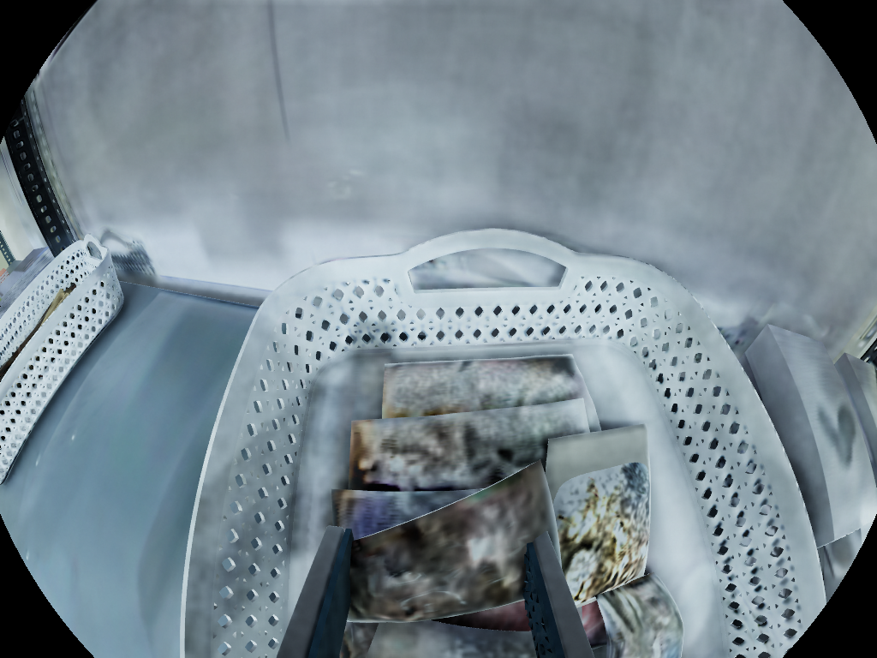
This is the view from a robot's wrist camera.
How far does the camera sit from the white basket seen at <306, 492>, in centimeters? Just the number. 15.3
Left or right of the claw is the white basket seen at <306, 492>? left
